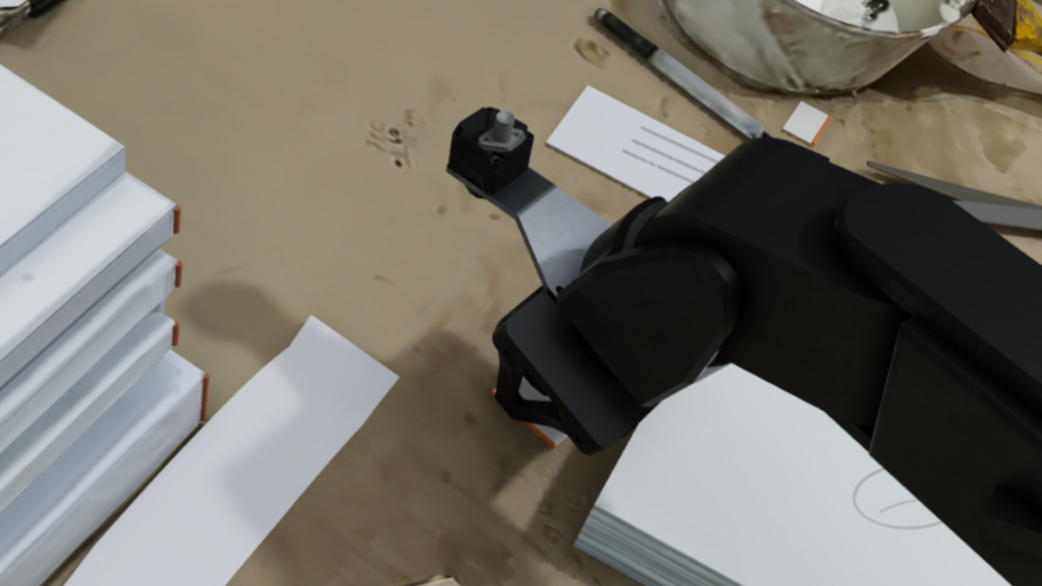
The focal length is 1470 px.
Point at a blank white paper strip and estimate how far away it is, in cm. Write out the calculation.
Location: (153, 584)
Edges: (171, 459), (264, 538)
Size in pixels = √((264 − 171)² + (538 − 459)²) = 122 px
Physical size ≈ 5.5 cm
Depth = focal length × physical size / size in pixels = 1470 × 5.5 / 122 = 66.3 cm
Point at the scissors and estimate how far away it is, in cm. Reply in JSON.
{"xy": [986, 209], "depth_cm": 80.3}
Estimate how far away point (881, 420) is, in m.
0.483
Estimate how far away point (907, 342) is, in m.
0.455
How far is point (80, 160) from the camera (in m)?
0.521
